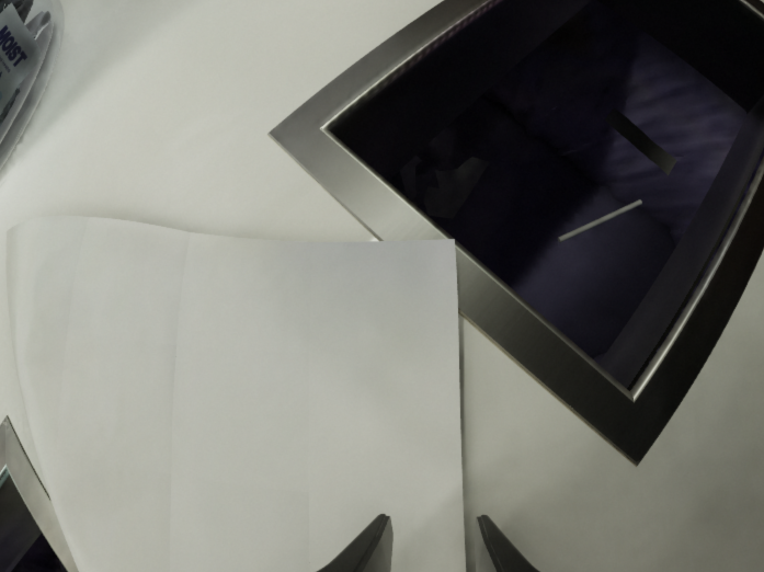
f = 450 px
Getting the TCP in line with the spot at (495, 353) takes 2.0 cm to the right and 1.4 cm up.
Getting the TCP in line with the spot at (445, 361) takes 0.3 cm to the right and 1.4 cm up.
Getting the TCP in line with the spot at (114, 408) takes 11.4 cm to the left and 0.3 cm up.
Depth-wise, along the approach, the spot at (114, 408) lies in front of the fingers by 2.7 cm.
